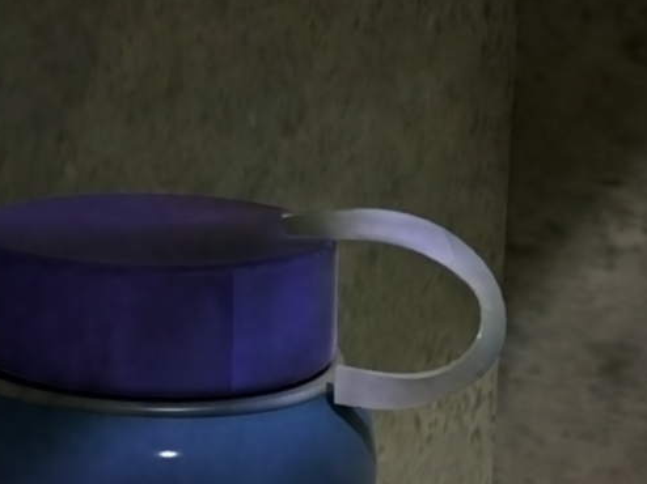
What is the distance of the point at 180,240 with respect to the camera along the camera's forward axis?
1.868 feet

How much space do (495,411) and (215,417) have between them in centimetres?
38.3

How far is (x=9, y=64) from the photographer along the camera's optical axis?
63.4 cm

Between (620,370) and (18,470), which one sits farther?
(620,370)

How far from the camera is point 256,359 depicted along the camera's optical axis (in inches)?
22.01

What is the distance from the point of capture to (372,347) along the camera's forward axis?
835 mm

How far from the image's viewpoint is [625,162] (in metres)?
0.903

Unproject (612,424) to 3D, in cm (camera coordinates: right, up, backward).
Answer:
(8.1, -5.1, -91.9)

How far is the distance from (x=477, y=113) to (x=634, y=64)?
1.84 inches

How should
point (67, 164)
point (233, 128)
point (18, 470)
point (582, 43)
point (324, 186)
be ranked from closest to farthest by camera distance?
point (18, 470) → point (67, 164) → point (233, 128) → point (324, 186) → point (582, 43)

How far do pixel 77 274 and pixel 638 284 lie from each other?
379 millimetres

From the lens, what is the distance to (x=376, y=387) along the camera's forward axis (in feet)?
1.856

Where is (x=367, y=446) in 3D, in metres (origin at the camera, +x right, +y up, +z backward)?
(0.008, -0.036, -0.580)

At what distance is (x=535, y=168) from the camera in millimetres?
913

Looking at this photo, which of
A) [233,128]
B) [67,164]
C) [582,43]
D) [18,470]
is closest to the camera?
[18,470]

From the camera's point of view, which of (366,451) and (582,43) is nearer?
(366,451)

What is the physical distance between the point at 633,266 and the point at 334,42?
0.157 m

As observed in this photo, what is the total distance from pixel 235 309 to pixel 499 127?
0.358 m

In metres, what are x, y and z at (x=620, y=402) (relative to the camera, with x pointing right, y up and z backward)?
(0.083, -0.045, -0.917)

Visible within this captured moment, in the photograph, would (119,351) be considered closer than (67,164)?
Yes

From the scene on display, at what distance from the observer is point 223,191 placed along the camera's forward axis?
0.736m

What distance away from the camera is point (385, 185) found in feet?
2.721
